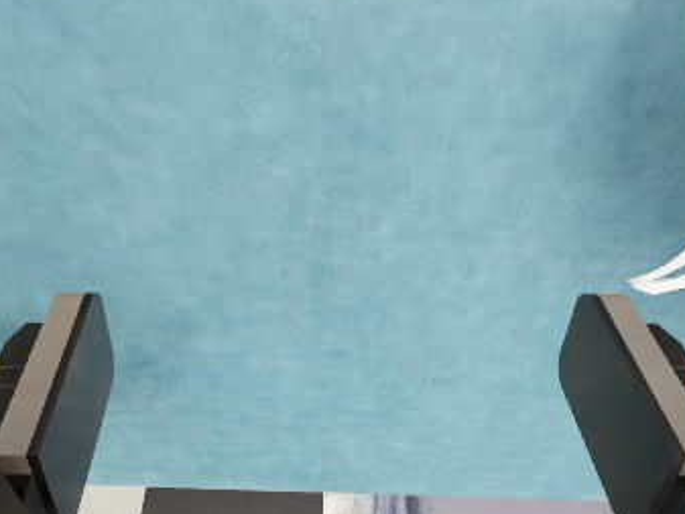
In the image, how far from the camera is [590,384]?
0.406 feet

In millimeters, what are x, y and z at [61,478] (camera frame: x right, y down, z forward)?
(-41, 33, 101)

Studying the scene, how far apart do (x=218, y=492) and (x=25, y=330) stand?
46.3cm

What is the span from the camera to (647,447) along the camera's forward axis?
10.5cm

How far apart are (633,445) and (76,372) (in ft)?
0.282

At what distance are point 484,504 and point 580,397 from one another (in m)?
0.553

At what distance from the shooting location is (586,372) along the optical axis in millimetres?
125

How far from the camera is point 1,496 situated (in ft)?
0.276

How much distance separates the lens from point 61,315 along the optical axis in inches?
4.44

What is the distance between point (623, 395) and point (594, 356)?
0.011 meters

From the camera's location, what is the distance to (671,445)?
99 millimetres

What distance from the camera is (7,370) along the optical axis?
0.108 meters

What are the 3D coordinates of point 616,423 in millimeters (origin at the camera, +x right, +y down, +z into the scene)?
(43, 26, 114)

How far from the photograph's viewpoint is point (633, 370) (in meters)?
0.110

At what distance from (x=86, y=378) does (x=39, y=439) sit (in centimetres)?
2.1

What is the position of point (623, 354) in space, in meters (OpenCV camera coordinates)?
(0.043, 0.015, 0.113)

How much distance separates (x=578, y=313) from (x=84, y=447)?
8.8 centimetres

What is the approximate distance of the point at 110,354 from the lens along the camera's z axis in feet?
0.424
